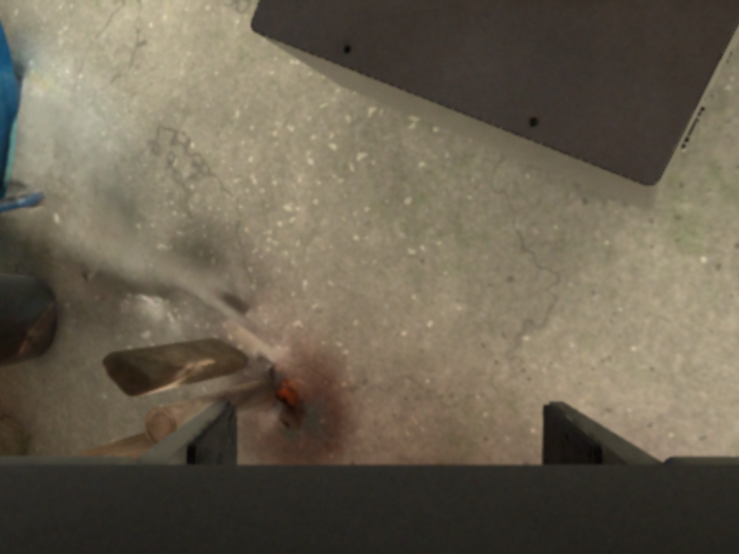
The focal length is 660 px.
Given 0.6 metres, is the blue bar @ <6, 203> nearer the camera than that? Return JSON. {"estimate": false}
Roughly how far is the blue bar @ <6, 203> from point <270, 397> in the actual scene in metres? Return JSON. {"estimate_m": 0.704}
Depth to point <506, 128>, please. (Unit: metres) Return JSON. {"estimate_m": 0.734}
